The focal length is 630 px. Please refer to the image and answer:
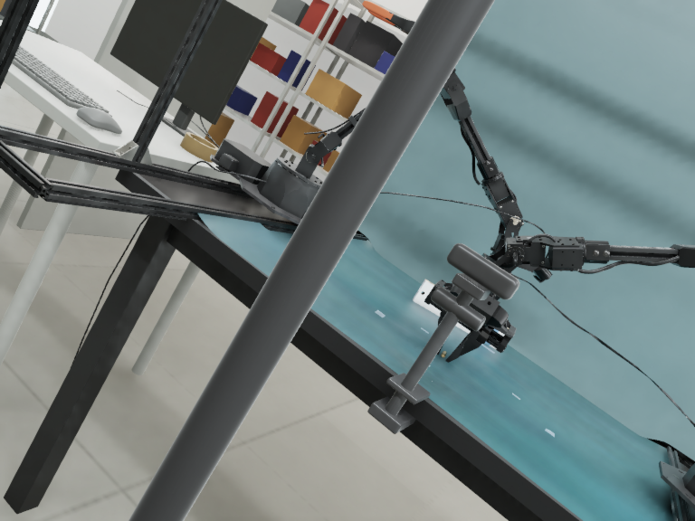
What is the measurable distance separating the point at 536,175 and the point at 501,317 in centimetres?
68.1

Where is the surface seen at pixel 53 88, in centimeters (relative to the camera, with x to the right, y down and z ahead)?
(-63.8, -37.5, 137.9)

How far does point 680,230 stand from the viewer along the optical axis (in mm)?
1377

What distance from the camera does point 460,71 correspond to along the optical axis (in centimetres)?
159.9

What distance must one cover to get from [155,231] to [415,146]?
0.761 meters

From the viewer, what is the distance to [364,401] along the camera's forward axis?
0.972m

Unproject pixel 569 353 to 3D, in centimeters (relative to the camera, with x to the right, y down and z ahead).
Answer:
(50.9, 21.2, 145.4)

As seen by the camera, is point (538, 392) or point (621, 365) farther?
point (621, 365)

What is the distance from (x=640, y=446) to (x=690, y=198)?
53.9cm

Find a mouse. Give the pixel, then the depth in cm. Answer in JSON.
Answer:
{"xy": [96, 119], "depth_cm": 129.1}

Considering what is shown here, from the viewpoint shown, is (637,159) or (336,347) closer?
(336,347)

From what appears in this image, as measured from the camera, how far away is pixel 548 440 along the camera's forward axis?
0.990m

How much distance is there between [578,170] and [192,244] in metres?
0.900

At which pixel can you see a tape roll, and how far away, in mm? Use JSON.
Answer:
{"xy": [188, 144], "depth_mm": 1615}

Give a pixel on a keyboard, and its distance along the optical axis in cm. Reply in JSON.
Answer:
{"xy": [32, 65], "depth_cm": 145.6}

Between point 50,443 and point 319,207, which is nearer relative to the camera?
point 319,207

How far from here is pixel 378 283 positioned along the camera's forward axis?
4.393 feet

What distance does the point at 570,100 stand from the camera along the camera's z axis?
1.484 metres

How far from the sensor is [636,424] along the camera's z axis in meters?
1.383

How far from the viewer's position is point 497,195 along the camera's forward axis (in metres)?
1.306
